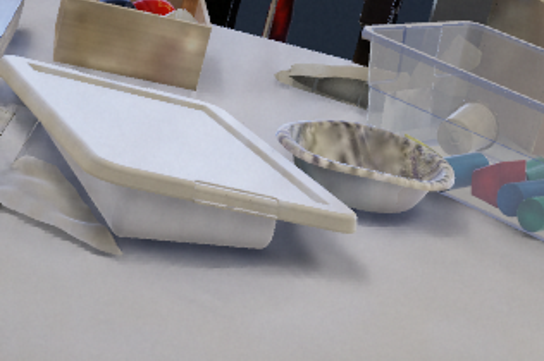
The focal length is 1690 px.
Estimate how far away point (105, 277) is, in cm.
108.5
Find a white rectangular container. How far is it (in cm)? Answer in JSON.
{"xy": [204, 141], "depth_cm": 131.5}
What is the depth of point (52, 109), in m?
1.225
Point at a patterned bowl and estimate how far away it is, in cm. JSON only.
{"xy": [350, 160], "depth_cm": 143.7}
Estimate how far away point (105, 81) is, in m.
1.414
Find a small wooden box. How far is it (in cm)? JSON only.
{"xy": [171, 57], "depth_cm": 153.9}
